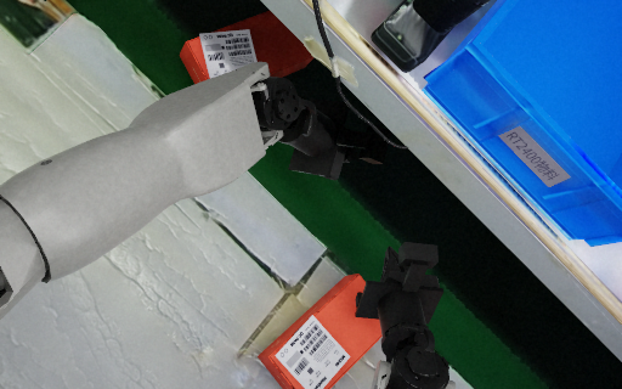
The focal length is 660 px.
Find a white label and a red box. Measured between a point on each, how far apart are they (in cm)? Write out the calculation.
White label: at (311, 370), depth: about 88.5 cm
Red box: at (273, 372), depth: about 89.9 cm
Difference in the image plane: about 5.2 cm
Depth difference = 89.9 - 88.5 = 1.4 cm
Total distance = sqrt(difference in the image plane^2 + depth difference^2) = sqrt(5.2^2 + 1.4^2) = 5.4 cm
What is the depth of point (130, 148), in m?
0.625
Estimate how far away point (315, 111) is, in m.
0.792
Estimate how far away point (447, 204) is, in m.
1.099
